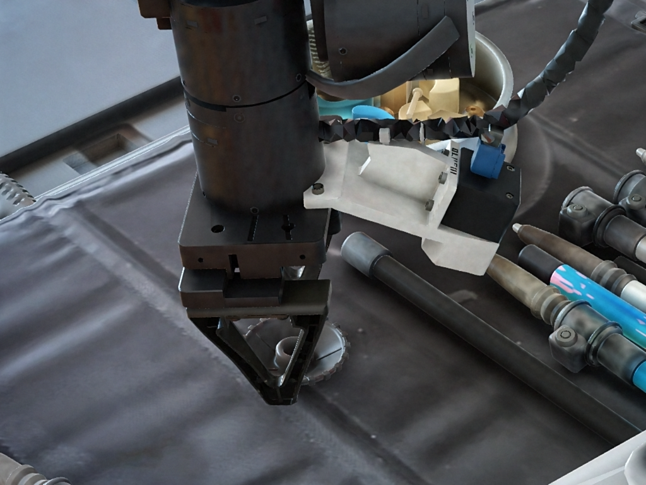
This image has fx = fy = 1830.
The estimated depth of point (508, 89) from the camera is 100.8 cm.
Comparing point (74, 19) with point (366, 177), the nearer to the camera is point (366, 177).
Point (217, 158) lies at roughly 78.7 cm from the camera.
Point (287, 372) appears at a camera distance of 83.1 cm.
